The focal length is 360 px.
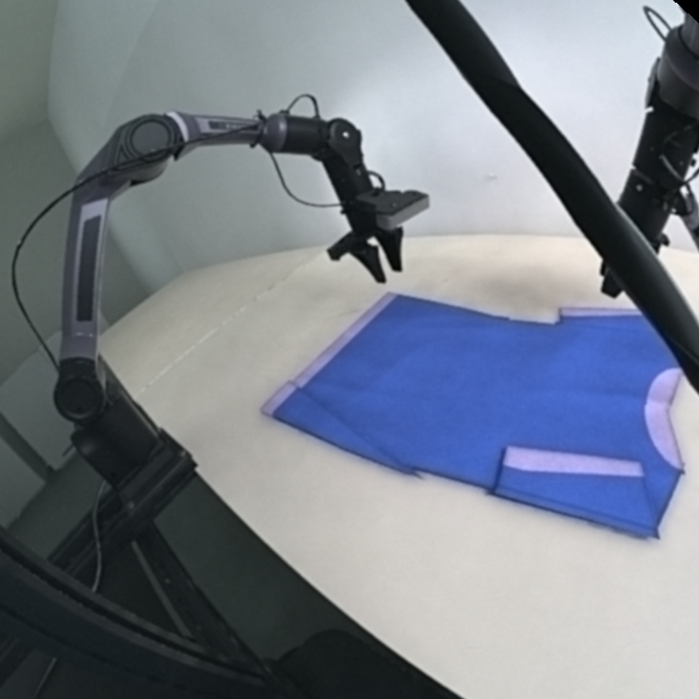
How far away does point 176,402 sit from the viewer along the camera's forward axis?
597mm

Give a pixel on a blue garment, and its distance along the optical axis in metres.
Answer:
[594,414], 0.269 metres

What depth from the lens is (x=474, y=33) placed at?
0.070 feet

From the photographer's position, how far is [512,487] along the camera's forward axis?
24.4 centimetres

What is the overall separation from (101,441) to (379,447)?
0.318 meters

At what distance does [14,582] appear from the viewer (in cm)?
7.0

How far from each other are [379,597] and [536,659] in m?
0.121

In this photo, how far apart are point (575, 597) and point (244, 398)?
0.472 meters

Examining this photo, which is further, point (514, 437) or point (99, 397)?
point (99, 397)

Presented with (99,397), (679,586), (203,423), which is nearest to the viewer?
(679,586)

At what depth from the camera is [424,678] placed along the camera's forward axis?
613 mm

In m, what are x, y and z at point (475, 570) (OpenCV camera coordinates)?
(0.091, 0.150, 0.208)

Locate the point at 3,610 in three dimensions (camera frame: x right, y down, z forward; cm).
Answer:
(-13.2, 9.2, 6.4)

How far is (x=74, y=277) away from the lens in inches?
12.01

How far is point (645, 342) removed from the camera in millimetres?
309

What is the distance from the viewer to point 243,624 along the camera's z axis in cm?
88.1

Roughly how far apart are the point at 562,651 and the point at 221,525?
1.416 metres

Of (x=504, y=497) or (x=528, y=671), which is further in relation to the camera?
(x=504, y=497)
